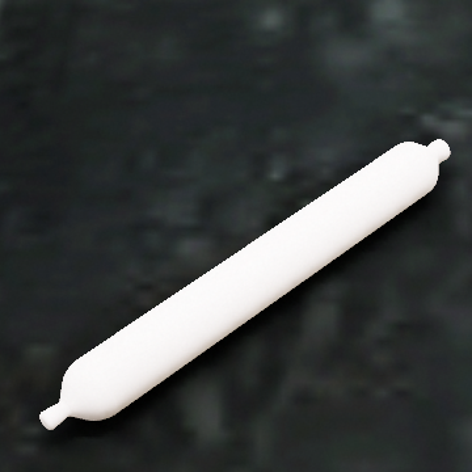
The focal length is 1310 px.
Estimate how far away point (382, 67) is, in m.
0.28
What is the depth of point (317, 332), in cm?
23.5
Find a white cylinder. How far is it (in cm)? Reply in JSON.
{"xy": [260, 281], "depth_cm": 22.9}
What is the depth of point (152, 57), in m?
0.28
